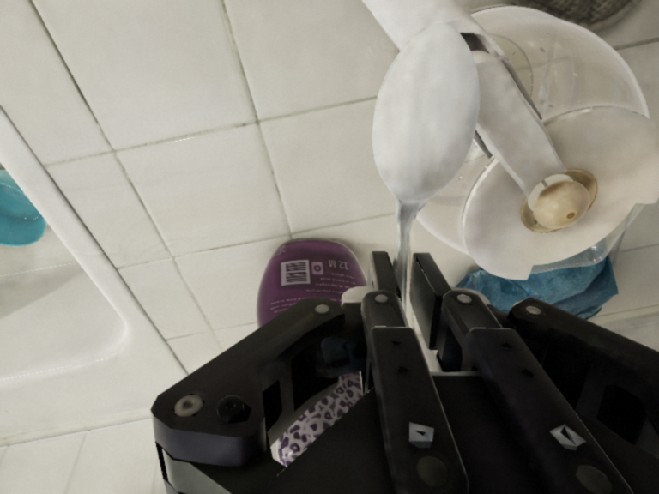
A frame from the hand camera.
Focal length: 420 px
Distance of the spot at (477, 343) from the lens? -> 0.100 meters
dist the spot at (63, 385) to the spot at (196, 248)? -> 0.275 meters
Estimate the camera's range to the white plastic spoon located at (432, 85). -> 0.117 meters
